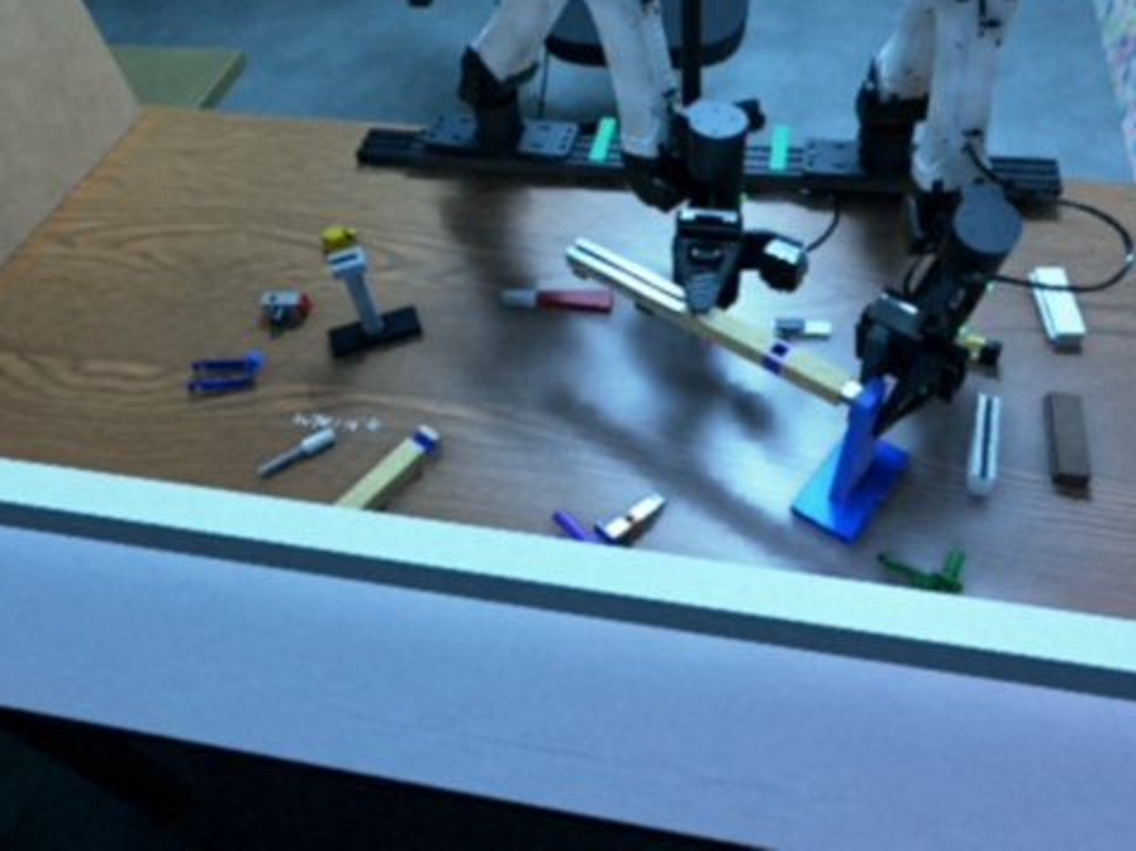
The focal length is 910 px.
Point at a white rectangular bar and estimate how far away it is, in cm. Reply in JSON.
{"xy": [1068, 329], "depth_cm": 97.5}
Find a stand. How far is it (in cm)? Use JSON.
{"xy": [355, 333], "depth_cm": 101.8}
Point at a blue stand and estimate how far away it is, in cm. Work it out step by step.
Position in the image: (863, 464)
Edges: (834, 444), (893, 481)
Apparent size = √((893 − 834)² + (481 − 444)²) = 70 px
Actual size ≈ 6.6 cm
Depth = focal length × actual size / apparent size = 910 × 6.6 / 70 = 85.8 cm
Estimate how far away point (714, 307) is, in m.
0.845
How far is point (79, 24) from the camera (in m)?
1.208
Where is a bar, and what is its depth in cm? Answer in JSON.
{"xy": [835, 393], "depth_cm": 78.0}
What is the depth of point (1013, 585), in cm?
80.7
